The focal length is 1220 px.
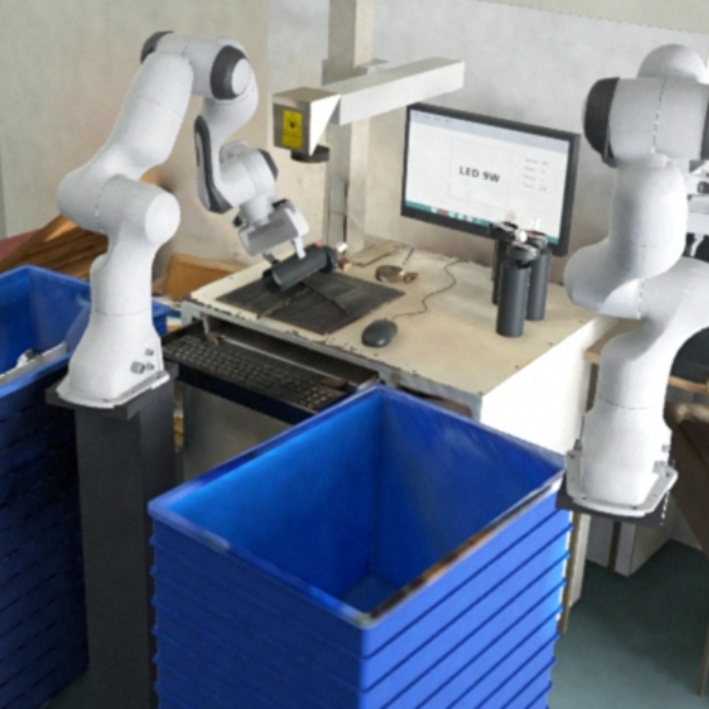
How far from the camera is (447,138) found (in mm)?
2826

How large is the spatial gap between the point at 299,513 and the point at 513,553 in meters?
0.448

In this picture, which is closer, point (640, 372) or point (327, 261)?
point (640, 372)

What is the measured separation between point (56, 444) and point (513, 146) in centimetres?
119.2

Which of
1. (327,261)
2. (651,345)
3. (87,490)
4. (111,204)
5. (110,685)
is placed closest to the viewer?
(651,345)

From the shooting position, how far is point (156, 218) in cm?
212.9

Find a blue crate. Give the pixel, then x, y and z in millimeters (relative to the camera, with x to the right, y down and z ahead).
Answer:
(321, 564), at (-65, 414, 2420)

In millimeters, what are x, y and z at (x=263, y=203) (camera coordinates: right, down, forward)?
(-205, -339, 2721)

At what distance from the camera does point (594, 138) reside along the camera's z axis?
171.5 centimetres

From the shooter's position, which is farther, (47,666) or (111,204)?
(47,666)

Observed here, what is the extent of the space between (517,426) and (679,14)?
99.9cm

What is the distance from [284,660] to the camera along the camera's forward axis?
1889 millimetres

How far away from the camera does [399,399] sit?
2385mm

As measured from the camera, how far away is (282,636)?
6.146 ft

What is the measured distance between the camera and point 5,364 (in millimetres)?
2940

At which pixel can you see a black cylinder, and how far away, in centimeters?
(278,273), 273.9 centimeters

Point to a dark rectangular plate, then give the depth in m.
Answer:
(363,300), 2.760 m

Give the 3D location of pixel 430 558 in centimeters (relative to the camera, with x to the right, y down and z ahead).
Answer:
(15.3, 40.7, 245.3)

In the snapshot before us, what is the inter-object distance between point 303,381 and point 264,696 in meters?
0.743

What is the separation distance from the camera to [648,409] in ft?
6.521
